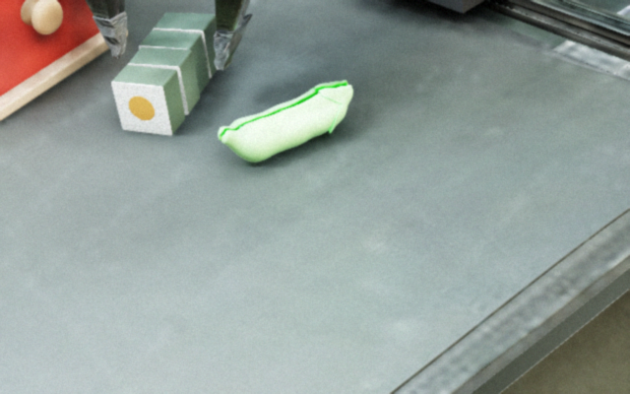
Input: With point (278,381) as zero, what's the depth of point (487,13) in centimeters? Round it. Leave out the unit.
Output: 28
Input: How do point (512,74) and point (520,255) compare, which is closer to the camera?
Output: point (520,255)
Input: Camera-wise, the green pea pod at (283,132) or point (404,3), which is closer?
Output: green pea pod at (283,132)
Input: The green pea pod at (283,132) is how far from the green block at (185,78) in centimeters? Round it. Leave out the unit.
Output: 9
Input: Distance between point (520,255) and point (284,191) please
Answer in centimeters. Round it. Leave out the unit.
Output: 15
Input: Could you tell me how far apart point (278,381) and point (487,13) really are in centimeters? Round it. Leave out the unit.
Output: 39
Input: Depth of point (284,191) from the viewer in centimeters? Round it. Leave out the unit.
Output: 79
